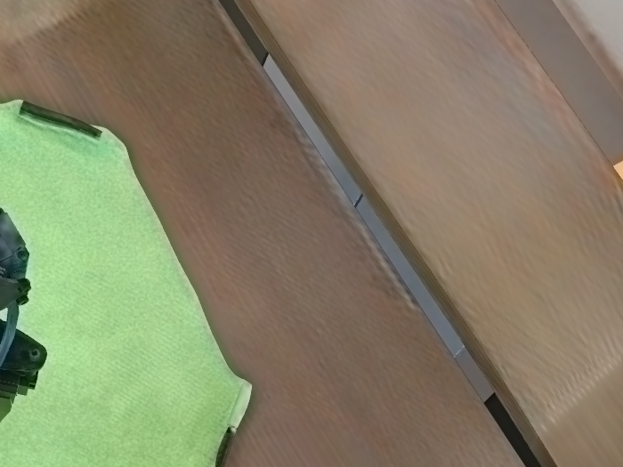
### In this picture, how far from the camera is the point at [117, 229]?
It's roughly 92.5 cm from the lens.

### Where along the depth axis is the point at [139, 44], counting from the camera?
Roughly 98.2 cm from the viewpoint.

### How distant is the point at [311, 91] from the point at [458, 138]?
They're about 7.9 cm apart.

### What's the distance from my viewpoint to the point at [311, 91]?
Its depth is about 84.7 cm.

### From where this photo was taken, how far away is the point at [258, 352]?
Close to 91.7 cm.

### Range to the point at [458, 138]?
The point at [458, 138] sits about 85.6 cm away.

